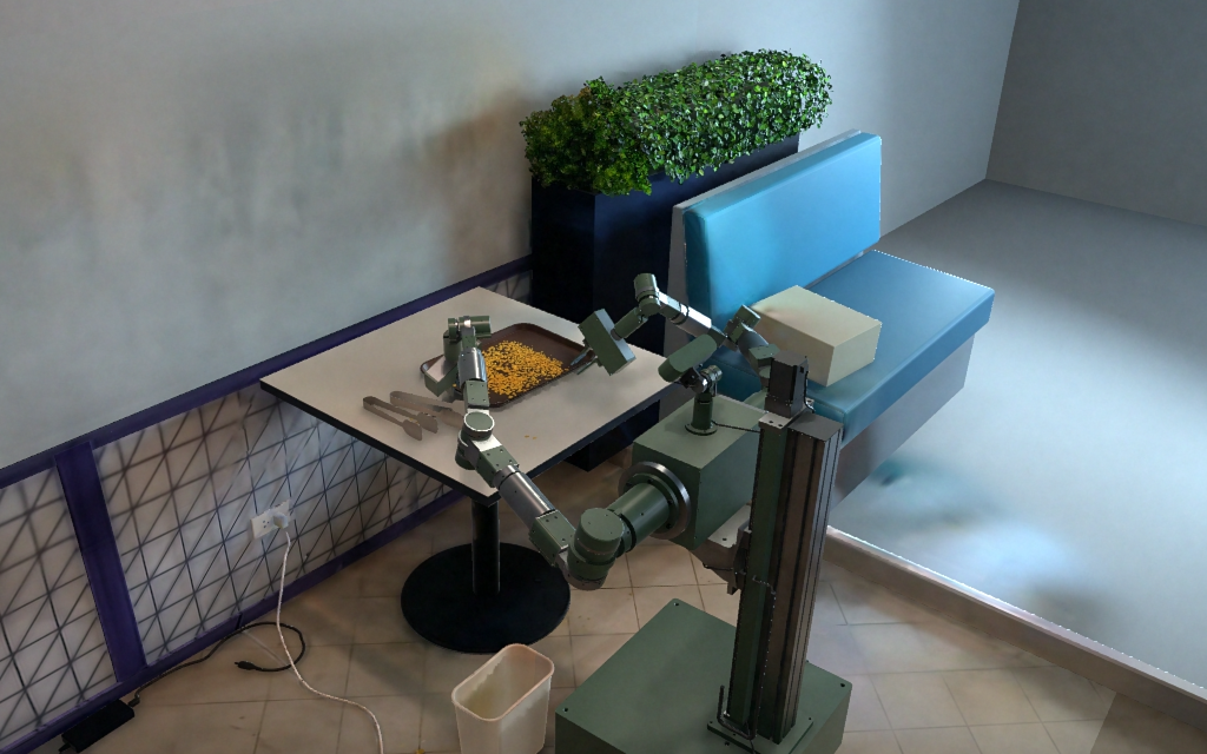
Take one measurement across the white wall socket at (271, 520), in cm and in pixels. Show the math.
Actual span: about 13.1 cm
Edges: (252, 531), (293, 510)
Span in the image = sqrt((293 - 252)^2 + (531 - 510)^2) = 46 px
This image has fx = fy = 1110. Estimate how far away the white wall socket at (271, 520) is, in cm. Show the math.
Distance from the camera = focal length * actual span / span in the image = 1110 * 13.1 / 46 = 316.1 cm
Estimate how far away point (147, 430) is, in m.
2.674
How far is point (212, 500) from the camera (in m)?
2.892
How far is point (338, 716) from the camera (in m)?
2.817
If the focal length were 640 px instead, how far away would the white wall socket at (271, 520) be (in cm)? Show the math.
Distance from the camera = focal length * actual span / span in the image = 640 * 13.1 / 46 = 182.3 cm
